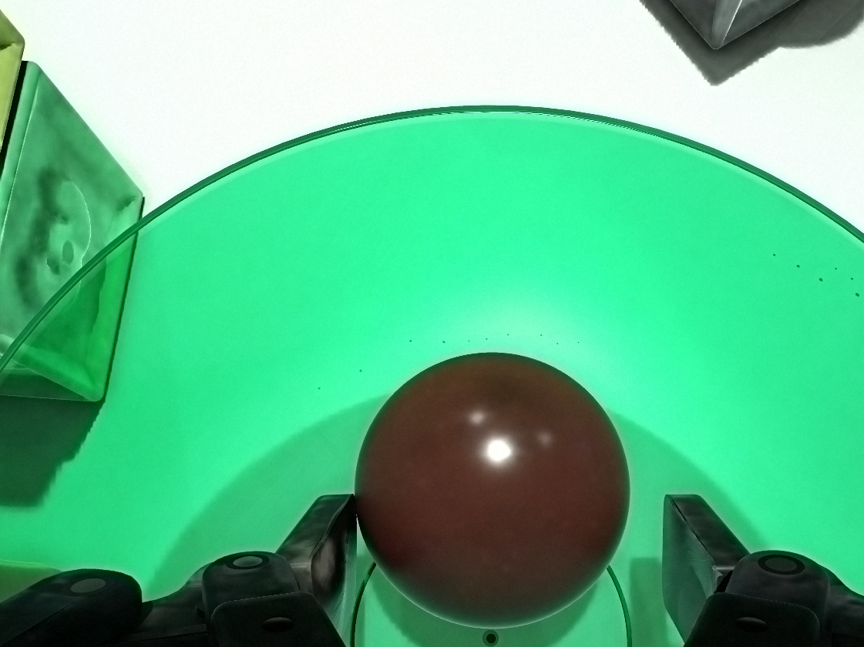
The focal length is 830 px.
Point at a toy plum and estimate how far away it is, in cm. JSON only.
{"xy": [481, 514], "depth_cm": 13.7}
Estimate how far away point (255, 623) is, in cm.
8.4
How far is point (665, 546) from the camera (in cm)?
15.5
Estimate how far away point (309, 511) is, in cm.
14.5
